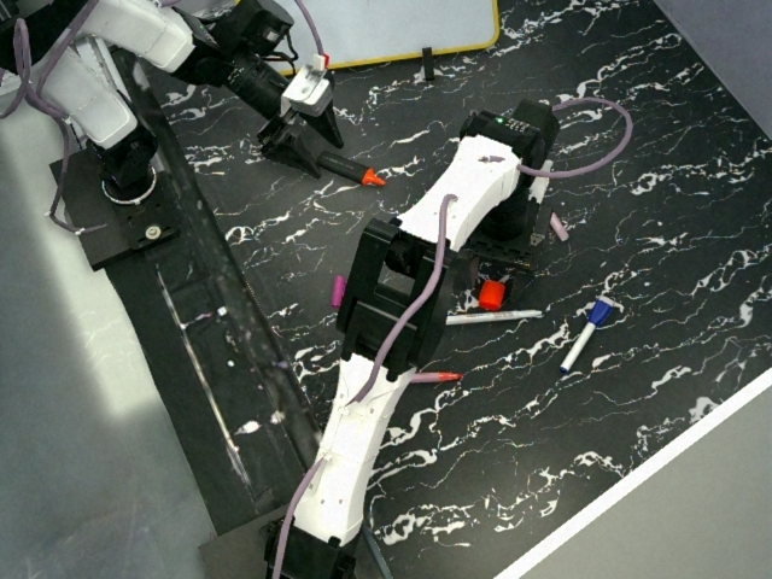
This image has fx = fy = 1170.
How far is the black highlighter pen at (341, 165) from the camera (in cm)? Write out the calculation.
Real size ≈ 10.1 cm
Opposite edges: (317, 156), (384, 183)
Size in pixels = √((384 - 317)² + (183 - 156)²) = 72 px
Depth = focal length · real size / size in pixels = 1170 · 10.1 / 72 = 164.1 cm
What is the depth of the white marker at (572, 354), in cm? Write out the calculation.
Real size ≈ 7.3 cm
Opposite edges: (561, 372), (592, 324)
Size in pixels = √((592 - 561)² + (372 - 324)²) = 57 px
Depth = focal length · real size / size in pixels = 1170 · 7.3 / 57 = 149.8 cm
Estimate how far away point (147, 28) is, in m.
1.32
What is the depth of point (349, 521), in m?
1.16
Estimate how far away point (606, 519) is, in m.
0.42
